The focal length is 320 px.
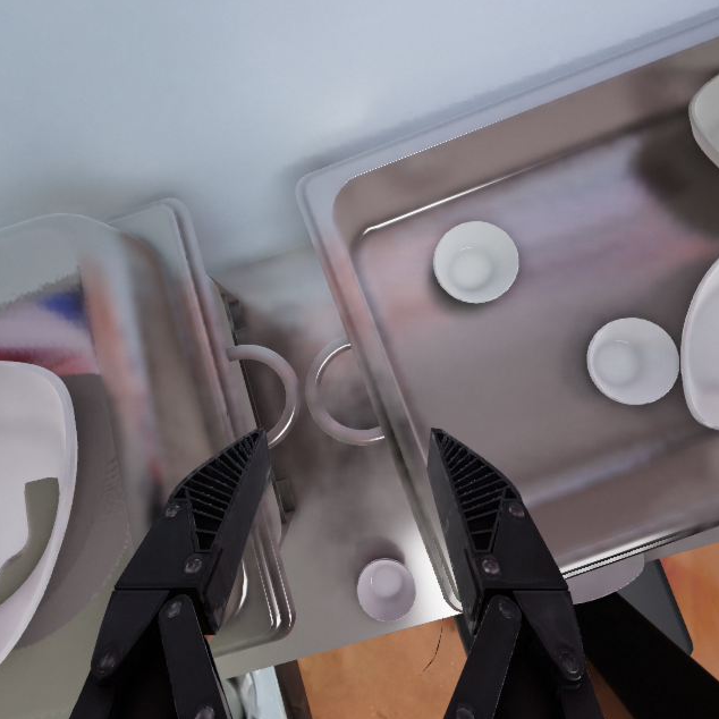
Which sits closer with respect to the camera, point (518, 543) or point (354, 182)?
point (518, 543)

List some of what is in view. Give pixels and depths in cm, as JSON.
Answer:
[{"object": "steel chafing dish", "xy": [231, 402], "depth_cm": 23.5}, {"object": "small white bowl", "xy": [467, 260], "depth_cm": 29.6}]

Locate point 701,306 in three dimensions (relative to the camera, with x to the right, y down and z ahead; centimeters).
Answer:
(29.7, -4.6, 28.3)

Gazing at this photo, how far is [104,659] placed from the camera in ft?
0.249

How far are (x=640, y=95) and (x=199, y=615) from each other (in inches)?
17.05

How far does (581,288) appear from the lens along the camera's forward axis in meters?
0.293

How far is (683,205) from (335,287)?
12.89 inches

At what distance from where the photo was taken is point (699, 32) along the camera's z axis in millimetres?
232

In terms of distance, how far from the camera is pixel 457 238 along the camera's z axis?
28.8cm

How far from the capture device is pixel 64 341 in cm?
17.9

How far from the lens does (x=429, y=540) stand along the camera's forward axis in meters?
0.222

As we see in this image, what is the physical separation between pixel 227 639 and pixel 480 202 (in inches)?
15.72

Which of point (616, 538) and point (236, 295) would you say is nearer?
point (616, 538)

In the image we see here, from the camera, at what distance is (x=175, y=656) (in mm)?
76

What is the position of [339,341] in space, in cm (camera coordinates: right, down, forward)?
(-1.5, -1.3, 23.8)

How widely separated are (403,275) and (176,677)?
0.938 ft

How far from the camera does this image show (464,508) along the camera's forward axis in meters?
0.116

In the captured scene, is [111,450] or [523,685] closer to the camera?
[523,685]
